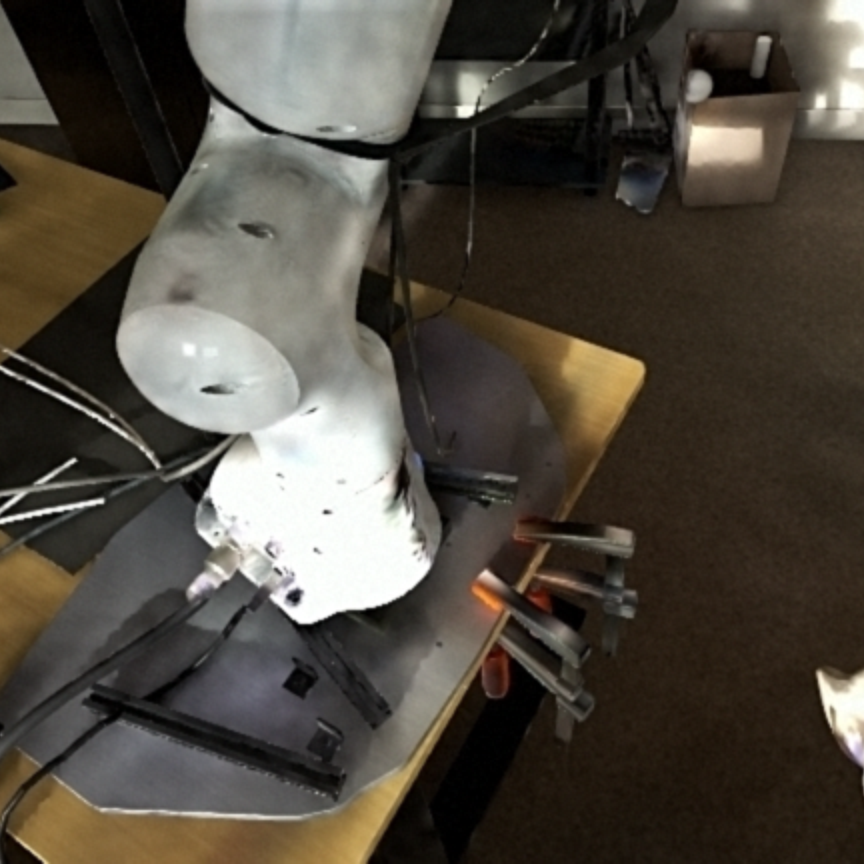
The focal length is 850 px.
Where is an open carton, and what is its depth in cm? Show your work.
Location: (733, 151)
Edge pixels: (736, 30), (736, 203)
Apparent span = 203 − 30 = 173 px
Actual span ≈ 42.6 cm
Depth = focal length × actual span ÷ apparent span = 850 × 42.6 ÷ 173 = 209.3 cm
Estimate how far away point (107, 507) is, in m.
0.842
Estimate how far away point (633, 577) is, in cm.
156.2
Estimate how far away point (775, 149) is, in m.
2.056
